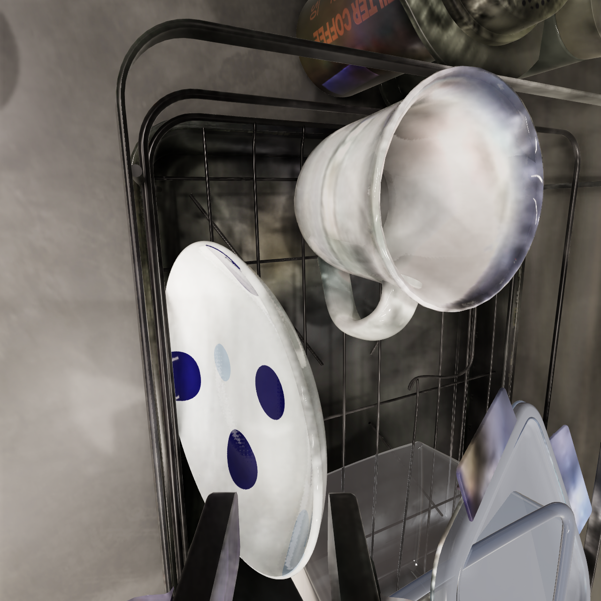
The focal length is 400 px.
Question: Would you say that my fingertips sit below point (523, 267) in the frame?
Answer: yes

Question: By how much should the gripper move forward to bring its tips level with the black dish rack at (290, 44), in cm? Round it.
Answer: about 6cm

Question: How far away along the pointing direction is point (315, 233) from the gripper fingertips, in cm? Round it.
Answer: about 11cm

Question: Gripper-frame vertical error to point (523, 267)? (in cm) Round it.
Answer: up 3cm

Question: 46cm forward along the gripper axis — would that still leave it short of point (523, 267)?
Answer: no

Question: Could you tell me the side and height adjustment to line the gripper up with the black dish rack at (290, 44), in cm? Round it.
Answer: right 0cm; up 13cm

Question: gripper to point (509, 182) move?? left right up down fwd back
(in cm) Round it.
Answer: right 10cm; up 9cm; forward 10cm

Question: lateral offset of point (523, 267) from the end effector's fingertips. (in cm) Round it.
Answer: right 18cm

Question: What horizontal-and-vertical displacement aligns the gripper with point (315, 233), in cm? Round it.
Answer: right 1cm; up 7cm

